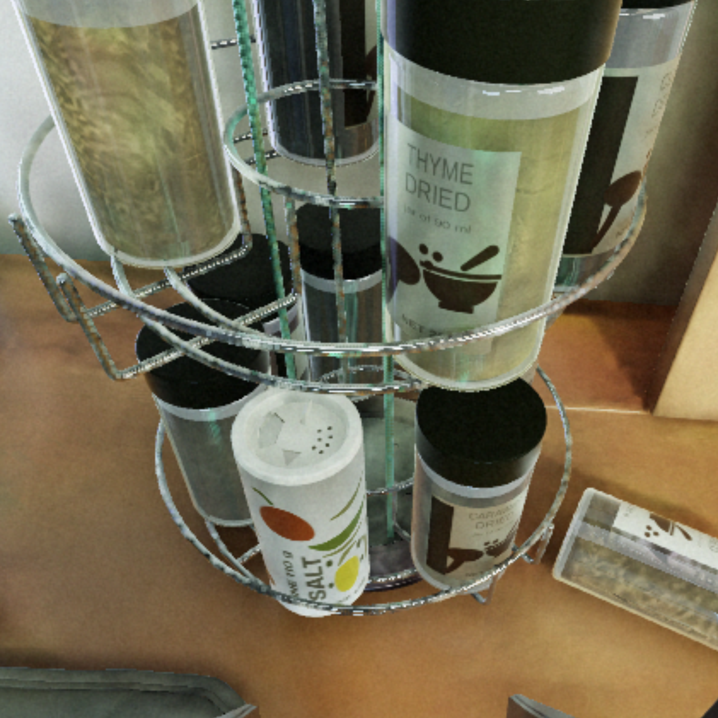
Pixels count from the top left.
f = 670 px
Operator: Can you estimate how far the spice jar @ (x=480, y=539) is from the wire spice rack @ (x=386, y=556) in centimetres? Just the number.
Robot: 6.9
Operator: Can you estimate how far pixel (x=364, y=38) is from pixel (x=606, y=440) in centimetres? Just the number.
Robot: 22.7
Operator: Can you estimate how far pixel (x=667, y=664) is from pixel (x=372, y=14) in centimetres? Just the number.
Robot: 26.7
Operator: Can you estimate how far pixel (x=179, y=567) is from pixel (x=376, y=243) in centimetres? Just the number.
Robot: 16.5
